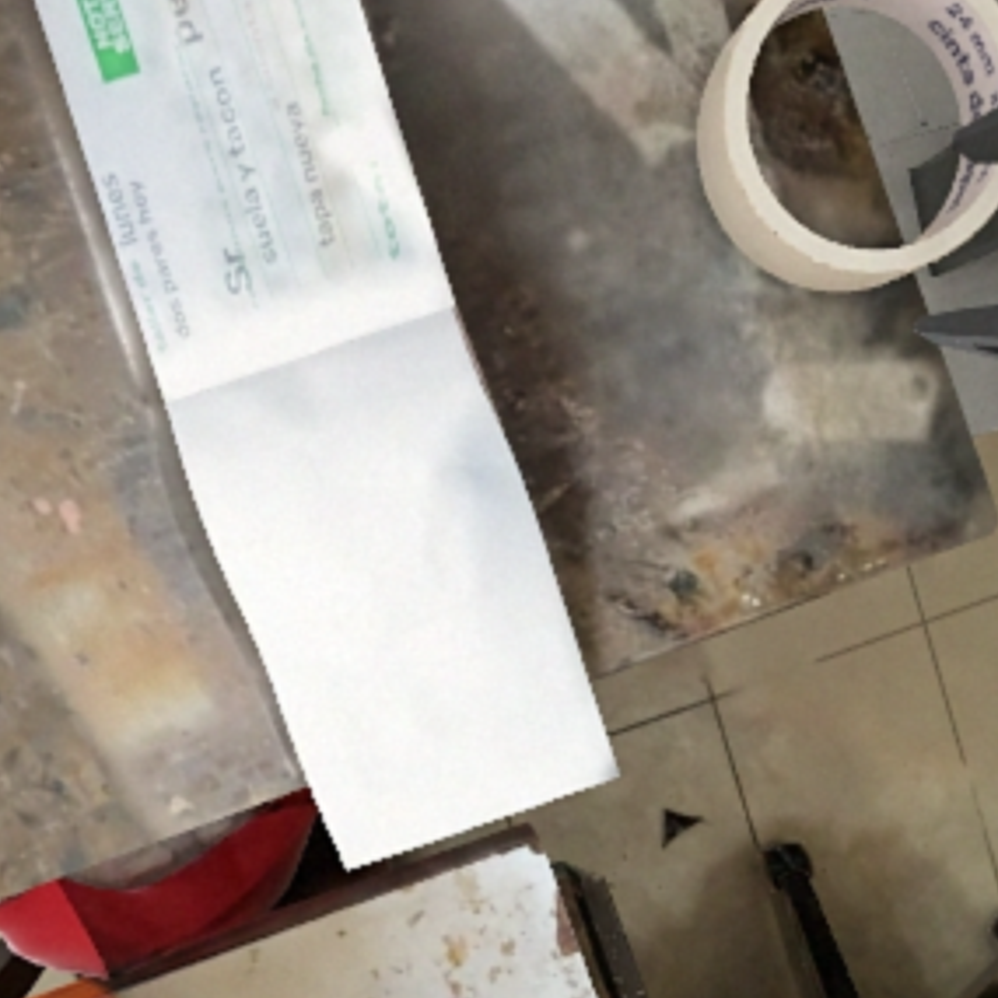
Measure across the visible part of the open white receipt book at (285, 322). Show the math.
Real size ~ 9.5 cm
Edges: (154, 366), (444, 269)
Size in the image = sqrt((444 - 154)**2 + (366 - 269)**2) = 306 px
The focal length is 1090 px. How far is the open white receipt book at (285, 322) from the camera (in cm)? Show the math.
Depth = focal length * real size / size in the image = 1090 * 9.5 / 306 = 33.8 cm
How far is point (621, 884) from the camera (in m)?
1.558
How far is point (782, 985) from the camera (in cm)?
159.5
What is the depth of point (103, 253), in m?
0.342
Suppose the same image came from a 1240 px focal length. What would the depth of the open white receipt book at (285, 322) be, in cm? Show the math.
Depth = focal length * real size / size in the image = 1240 * 9.5 / 306 = 38.5 cm
